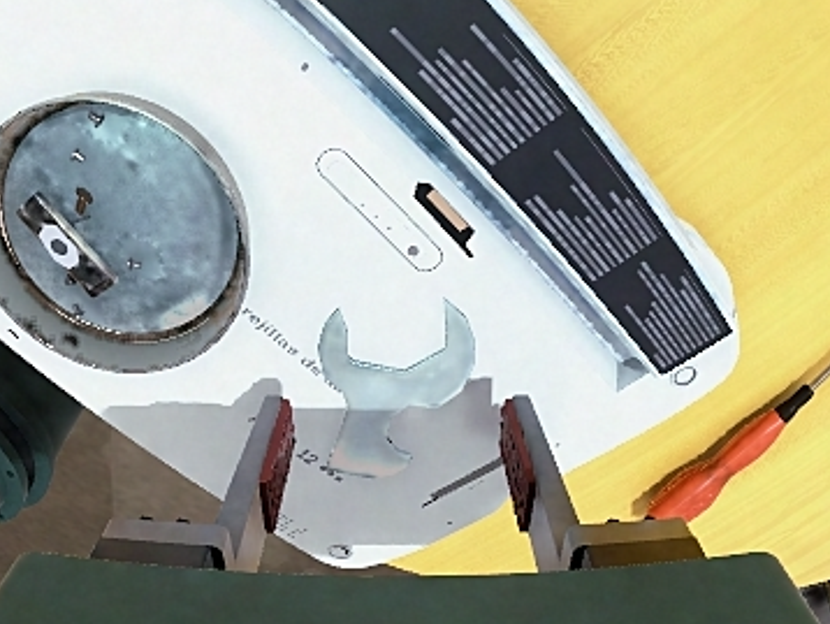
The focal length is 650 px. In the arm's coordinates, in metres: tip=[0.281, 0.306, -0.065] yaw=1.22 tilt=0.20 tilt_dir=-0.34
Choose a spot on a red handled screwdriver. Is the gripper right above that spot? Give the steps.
Red handled screwdriver: at (680, 502)
Spot straight below the gripper: (397, 365)
Error right in the image ≈ 0.128 m
Error up in the image ≈ -0.088 m
Image right, in the arm's axes = (cos(yaw), sin(yaw)) = (cos(1.22), sin(1.22)) = (0.344, 0.939)
Image up, in the arm's axes = (-sin(yaw), cos(yaw)) = (-0.939, 0.344)
Move = error right × image right + error up × image up = 0.128 × (0.344, 0.939) + (-0.088) × (-0.939, 0.344) = (0.127, 0.090) m
New position = tip + move = (0.281, 0.306) + (0.127, 0.090) = (0.408, 0.396) m
Length of the move = √(0.127² + 0.090²) = 0.156 m
Lined up (within 0.02 m)? 0.156 ≥ 0.02, so no
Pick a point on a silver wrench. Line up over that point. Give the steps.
Silver wrench: at (434, 386)
Spot straight below the gripper: (397, 365)
Error right in the image ≈ 0.012 m
Error up in the image ≈ -0.007 m
Image right, in the arm's axes = (cos(yaw), sin(yaw)) = (cos(1.22), sin(1.22)) = (0.344, 0.939)
Image up, in the arm's axes = (-sin(yaw), cos(yaw)) = (-0.939, 0.344)
Move = error right × image right + error up × image up = 0.012 × (0.344, 0.939) + (-0.007) × (-0.939, 0.344) = (0.011, 0.009) m
New position = tip + move = (0.281, 0.306) + (0.011, 0.009) = (0.292, 0.315) m
Length of the move = √(0.011² + 0.009²) = 0.014 m
Already lined up (within 0.02 m)? 0.014 < 0.02, so yes
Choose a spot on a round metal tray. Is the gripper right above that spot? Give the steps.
Round metal tray: at (179, 230)
Spot straight below the gripper: (397, 365)
Error right in the image ≈ -0.063 m
Error up in the image ≈ 0.049 m
Image right, in the arm's axes = (cos(yaw), sin(yaw)) = (cos(1.22), sin(1.22)) = (0.344, 0.939)
Image up, in the arm's axes = (-sin(yaw), cos(yaw)) = (-0.939, 0.344)
Move = error right × image right + error up × image up = -0.063 × (0.344, 0.939) + 0.049 × (-0.939, 0.344) = (-0.068, -0.042) m
New position = tip + move = (0.281, 0.306) + (-0.068, -0.042) = (0.213, 0.264) m
Length of the move = √((-0.068)² + (-0.042)²) = 0.080 m
Lined up (within 0.02 m)? 0.080 ≥ 0.02, so no
